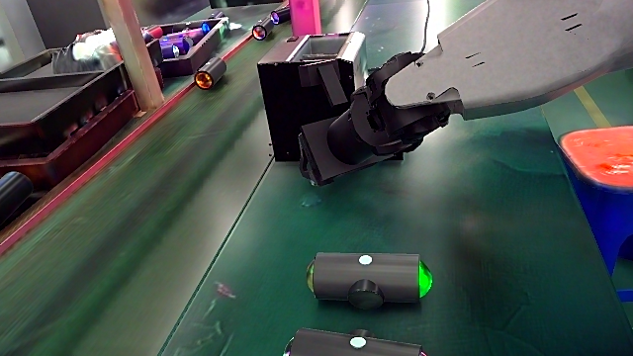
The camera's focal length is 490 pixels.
**How far back from the lens is the dark grey light near x=380, y=273? Tell me briefly.**
Maybe 43.4 cm.

**What distance separates the dark grey light near x=380, y=273 from the post near x=152, y=92? Tell me briefly.**
Just about 70.1 cm.

**Checking: how far is the post near x=152, y=92 from my camera right now? Tell me briefly.**
About 96.4 cm.

